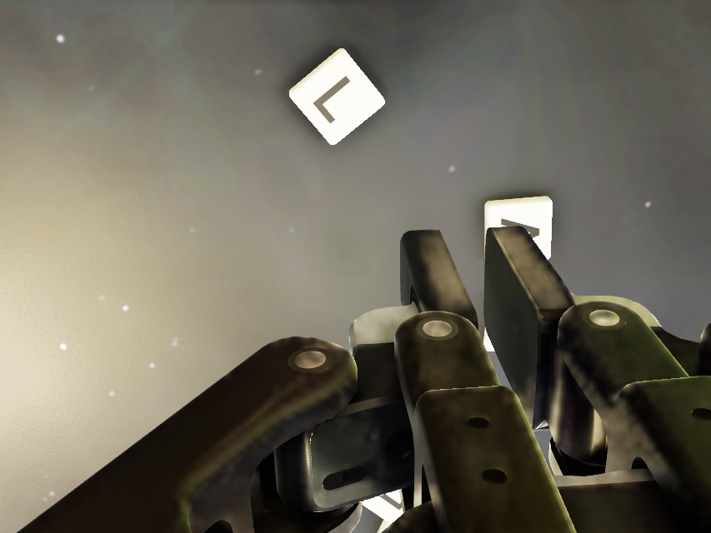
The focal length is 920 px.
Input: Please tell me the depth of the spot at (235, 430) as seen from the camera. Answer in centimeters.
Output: 10.6 cm.
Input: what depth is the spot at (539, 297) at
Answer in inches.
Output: 5.5 in.
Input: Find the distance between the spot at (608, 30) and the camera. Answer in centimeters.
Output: 24.4 cm.
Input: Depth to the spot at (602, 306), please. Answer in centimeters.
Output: 13.2 cm.
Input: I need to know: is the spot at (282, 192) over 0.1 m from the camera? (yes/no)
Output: Yes.
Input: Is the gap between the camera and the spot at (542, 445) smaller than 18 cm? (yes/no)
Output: No.
